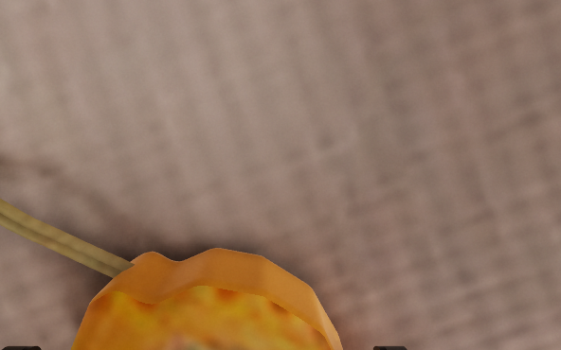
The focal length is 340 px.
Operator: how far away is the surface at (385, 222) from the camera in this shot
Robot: About 10.6 cm
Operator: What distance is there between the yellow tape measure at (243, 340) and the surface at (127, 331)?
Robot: About 2.5 cm
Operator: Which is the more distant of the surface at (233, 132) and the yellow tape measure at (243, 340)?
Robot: The surface at (233, 132)
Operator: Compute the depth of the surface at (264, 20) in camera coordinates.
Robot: About 9.8 cm
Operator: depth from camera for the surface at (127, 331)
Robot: About 7.2 cm
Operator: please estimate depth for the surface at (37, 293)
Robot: About 10.1 cm
